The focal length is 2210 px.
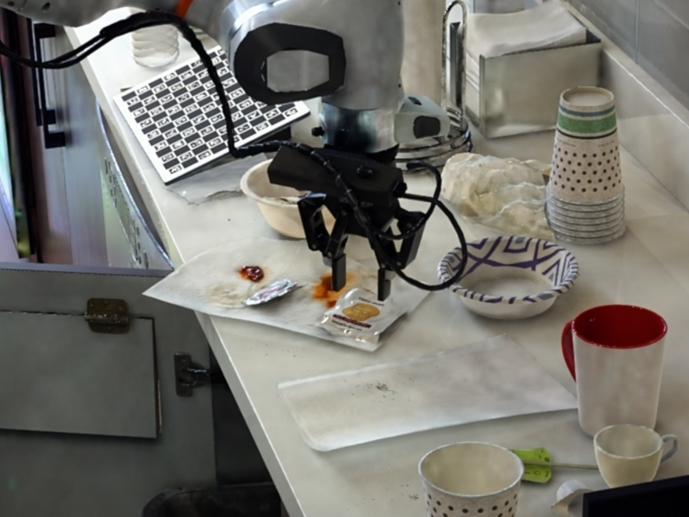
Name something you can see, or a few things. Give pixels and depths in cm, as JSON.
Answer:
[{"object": "sachet", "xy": [349, 317], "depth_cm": 233.9}, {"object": "upturned paper cup", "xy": [583, 147], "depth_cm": 247.0}, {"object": "white mug", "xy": [598, 348], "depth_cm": 207.0}, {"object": "white paper sheet", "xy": [355, 410], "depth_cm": 218.5}]

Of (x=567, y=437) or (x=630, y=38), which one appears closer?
(x=567, y=437)

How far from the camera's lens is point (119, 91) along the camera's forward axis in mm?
2982

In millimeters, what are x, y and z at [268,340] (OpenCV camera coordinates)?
(-80, 86, 2327)

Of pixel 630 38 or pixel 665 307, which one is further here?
pixel 630 38

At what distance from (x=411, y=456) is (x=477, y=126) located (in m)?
0.806

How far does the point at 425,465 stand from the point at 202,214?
80.4 centimetres

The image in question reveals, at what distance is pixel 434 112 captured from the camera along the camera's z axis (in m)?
2.259

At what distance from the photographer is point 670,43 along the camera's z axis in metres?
2.612

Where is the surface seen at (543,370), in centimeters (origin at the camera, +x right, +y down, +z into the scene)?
(20.2, 11.3, 225.2)

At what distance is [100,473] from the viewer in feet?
8.849

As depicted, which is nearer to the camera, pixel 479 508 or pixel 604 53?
pixel 479 508

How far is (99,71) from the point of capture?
305.4 centimetres

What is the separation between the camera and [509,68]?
108.64 inches

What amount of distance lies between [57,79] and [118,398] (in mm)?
1092

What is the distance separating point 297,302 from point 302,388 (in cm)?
19.3

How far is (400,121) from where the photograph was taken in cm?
223.5

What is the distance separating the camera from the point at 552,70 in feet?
9.113
